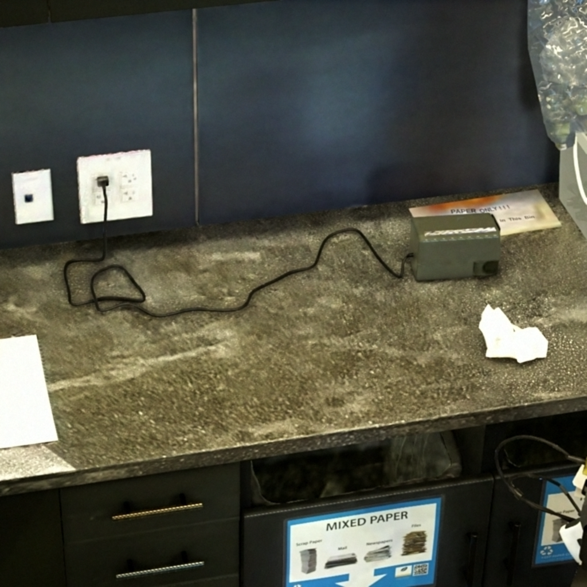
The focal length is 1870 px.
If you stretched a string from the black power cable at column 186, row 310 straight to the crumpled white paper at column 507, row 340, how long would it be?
Around 0.58 m, point to point.
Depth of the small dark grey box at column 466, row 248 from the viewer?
Approximately 3.44 m.
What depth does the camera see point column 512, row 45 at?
About 3.52 m from the camera.
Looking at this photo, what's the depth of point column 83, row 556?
3.21 m or so.
